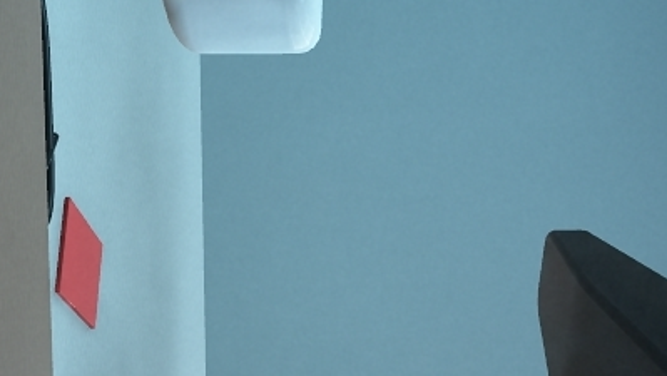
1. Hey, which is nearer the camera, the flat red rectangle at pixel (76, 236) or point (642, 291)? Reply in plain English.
Point (642, 291), it seems.
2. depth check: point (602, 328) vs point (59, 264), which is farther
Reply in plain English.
Point (59, 264), by depth.
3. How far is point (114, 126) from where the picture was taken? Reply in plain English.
Point (114, 126) sits about 0.813 m away.
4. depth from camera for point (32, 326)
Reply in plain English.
Depth: 0.550 m.
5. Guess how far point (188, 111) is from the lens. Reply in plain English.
Maybe 1.219 m.
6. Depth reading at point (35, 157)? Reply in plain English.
The depth is 0.556 m.
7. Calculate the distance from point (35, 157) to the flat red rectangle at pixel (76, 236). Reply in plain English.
roughly 0.129 m
